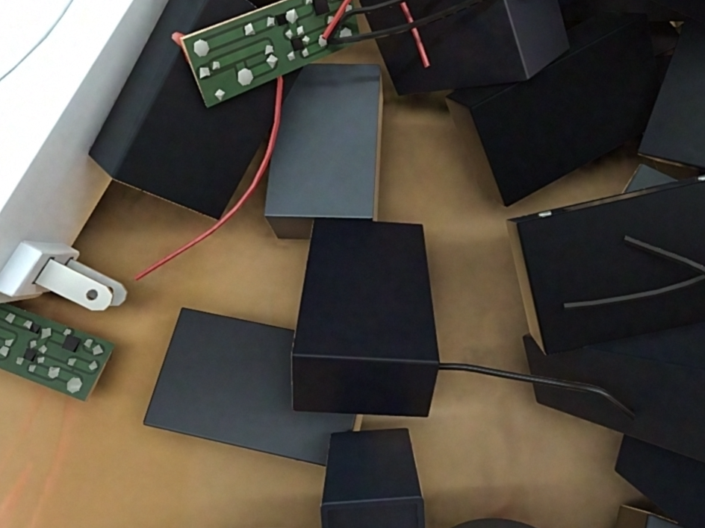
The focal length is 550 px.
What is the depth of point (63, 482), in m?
0.137
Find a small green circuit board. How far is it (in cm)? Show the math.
Position in the image: (10, 346)
Endpoints: (15, 374), (38, 316)
Span in pixels = sqrt((38 - 15)^2 + (374 - 316)^2) = 62 px
Physical span: about 1.5 cm
Distance = focal length * physical span / span in pixels = 550 * 1.5 / 62 = 13.3 cm
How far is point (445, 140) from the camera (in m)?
0.166
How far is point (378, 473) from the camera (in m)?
0.099
